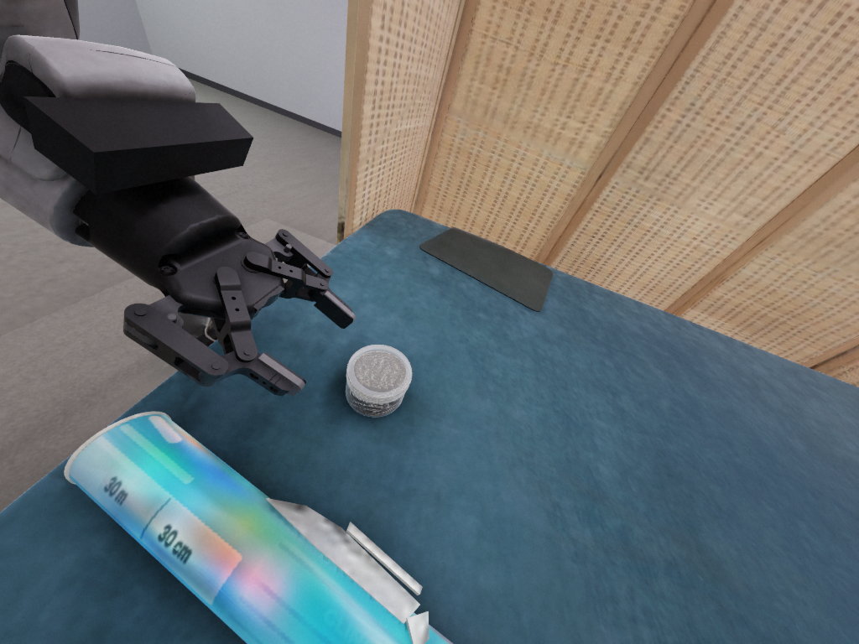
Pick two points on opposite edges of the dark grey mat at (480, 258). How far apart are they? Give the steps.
Actual span ~ 25.9 cm
Opposite edges: (435, 236), (547, 292)
Apparent span = sqrt((547 - 435)**2 + (292 - 236)**2) = 125 px
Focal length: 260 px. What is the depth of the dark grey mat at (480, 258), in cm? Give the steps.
Depth = focal length * actual span / apparent span = 260 * 25.9 / 125 = 53.9 cm
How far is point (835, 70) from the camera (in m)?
0.520
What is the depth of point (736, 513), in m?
0.278
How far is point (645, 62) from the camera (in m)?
0.572
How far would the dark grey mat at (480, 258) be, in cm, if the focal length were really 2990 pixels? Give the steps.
Depth = focal length * actual span / apparent span = 2990 * 25.9 / 125 = 619.5 cm
